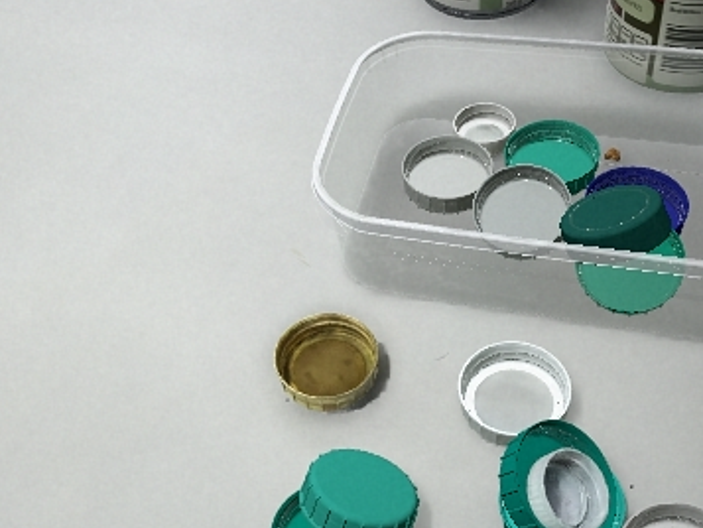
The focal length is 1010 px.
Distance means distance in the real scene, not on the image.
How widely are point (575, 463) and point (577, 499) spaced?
0.038 ft

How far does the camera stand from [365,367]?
39.9 cm

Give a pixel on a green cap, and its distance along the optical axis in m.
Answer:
(554, 436), 0.349 m

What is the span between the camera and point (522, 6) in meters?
0.535

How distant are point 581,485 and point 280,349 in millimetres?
125

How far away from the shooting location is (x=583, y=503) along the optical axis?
0.342 metres

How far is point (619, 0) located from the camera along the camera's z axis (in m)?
0.472

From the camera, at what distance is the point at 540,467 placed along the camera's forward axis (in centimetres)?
33.0

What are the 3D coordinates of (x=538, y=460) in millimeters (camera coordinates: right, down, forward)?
(62, 65, 338)

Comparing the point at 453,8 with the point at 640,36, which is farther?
the point at 453,8

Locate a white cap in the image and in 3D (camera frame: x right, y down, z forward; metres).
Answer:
(538, 389), at (0.070, 0.047, 0.385)

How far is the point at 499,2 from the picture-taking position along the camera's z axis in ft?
1.730

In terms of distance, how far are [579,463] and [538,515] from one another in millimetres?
25

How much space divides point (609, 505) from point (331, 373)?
0.383 ft

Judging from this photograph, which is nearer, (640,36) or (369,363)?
(369,363)

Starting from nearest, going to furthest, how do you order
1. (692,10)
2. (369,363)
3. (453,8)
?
(369,363), (692,10), (453,8)

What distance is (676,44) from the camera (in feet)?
1.519

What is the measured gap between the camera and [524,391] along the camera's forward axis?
0.385 metres

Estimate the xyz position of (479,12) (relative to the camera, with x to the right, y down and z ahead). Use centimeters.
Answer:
(6.7, -13.2, 53.3)
